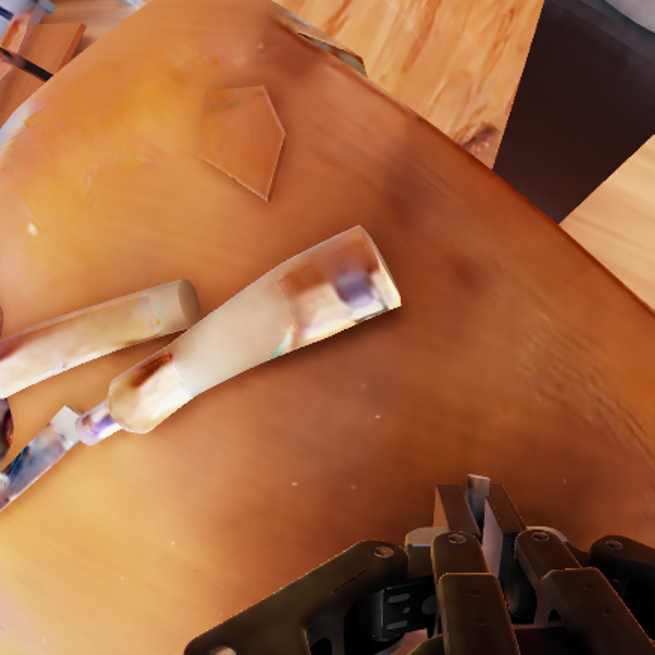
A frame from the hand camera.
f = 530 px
Estimate depth: the wood chisel seen at (343,293).

19.3 centimeters.

Need depth of the surface at (335,616) from the camera.

9.4 centimeters.

How far does the surface at (275,640) lie from the point of view of this shot?

8.0 centimeters.

